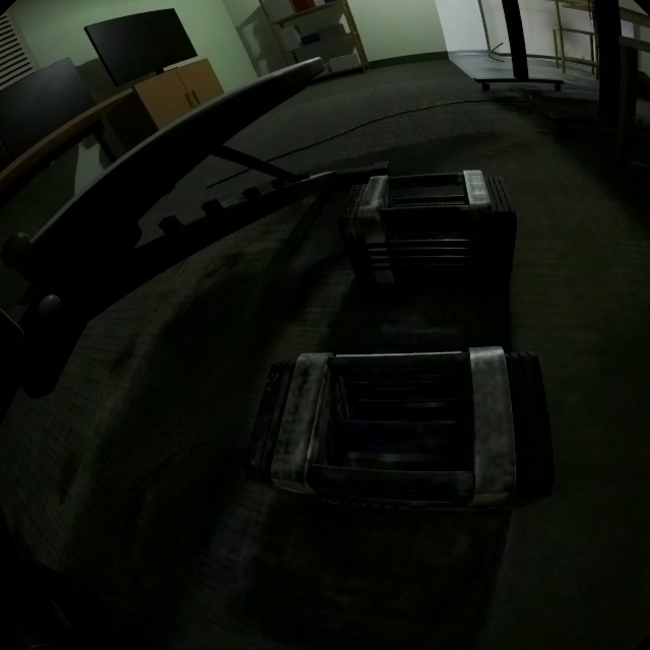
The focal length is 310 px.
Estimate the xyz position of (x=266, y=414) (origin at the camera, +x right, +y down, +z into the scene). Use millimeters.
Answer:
(-59, 91, 299)

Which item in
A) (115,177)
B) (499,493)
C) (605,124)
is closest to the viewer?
(499,493)

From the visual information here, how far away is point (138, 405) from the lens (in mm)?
585

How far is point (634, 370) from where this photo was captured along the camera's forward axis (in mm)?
301

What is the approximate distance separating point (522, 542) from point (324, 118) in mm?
2029

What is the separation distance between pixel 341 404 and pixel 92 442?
0.65 metres

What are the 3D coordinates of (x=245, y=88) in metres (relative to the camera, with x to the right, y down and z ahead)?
(-0.112, -0.333, 0.336)

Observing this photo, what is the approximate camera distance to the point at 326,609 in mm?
268

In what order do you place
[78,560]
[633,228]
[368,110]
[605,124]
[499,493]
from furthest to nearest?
[368,110] → [605,124] → [633,228] → [78,560] → [499,493]

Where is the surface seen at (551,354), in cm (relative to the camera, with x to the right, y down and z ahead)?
(34.2, 4.5, 37.7)

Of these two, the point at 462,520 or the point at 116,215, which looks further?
the point at 462,520

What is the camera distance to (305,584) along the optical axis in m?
0.30

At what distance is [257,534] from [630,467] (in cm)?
52.5

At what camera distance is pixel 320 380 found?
0.29 meters

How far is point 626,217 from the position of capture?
46.3 centimetres

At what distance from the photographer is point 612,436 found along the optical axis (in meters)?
0.27

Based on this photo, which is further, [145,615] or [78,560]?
[78,560]

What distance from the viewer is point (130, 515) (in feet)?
1.38

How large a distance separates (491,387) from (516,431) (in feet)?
0.14

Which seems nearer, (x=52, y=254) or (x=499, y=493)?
(x=499, y=493)

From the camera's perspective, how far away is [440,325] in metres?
0.48

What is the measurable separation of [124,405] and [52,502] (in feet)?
1.24

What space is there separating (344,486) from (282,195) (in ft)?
1.92
